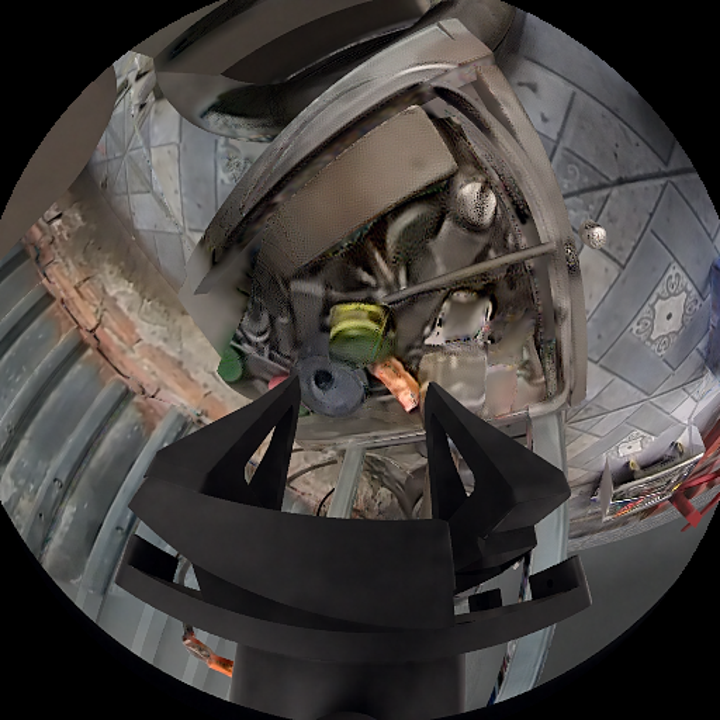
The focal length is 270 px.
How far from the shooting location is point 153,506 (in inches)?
1.54

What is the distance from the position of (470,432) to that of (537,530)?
176mm

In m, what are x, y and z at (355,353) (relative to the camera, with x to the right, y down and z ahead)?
(-0.003, -0.004, 0.177)

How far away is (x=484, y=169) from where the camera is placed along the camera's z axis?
10.8 centimetres

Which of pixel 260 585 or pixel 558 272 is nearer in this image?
pixel 260 585

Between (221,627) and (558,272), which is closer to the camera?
(221,627)

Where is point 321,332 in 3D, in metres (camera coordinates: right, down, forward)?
(-0.032, -0.023, 0.216)

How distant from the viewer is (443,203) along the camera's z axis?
12.6 centimetres

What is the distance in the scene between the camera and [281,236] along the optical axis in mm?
145

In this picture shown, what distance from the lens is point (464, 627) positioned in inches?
1.00

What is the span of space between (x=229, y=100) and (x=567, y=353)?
1.302 feet

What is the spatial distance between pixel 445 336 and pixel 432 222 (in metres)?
0.09

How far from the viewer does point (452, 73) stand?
2.55 inches

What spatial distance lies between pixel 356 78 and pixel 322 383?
217mm

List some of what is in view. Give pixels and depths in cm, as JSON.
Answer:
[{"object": "brown block", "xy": [405, 172], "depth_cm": 10.5}, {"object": "green yellow cylinder", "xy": [355, 342], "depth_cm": 17.2}, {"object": "rod", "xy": [536, 253], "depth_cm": 10.4}]

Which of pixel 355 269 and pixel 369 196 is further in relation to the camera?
pixel 355 269

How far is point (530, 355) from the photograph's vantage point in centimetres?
18.7

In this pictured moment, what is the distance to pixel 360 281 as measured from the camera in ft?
0.65
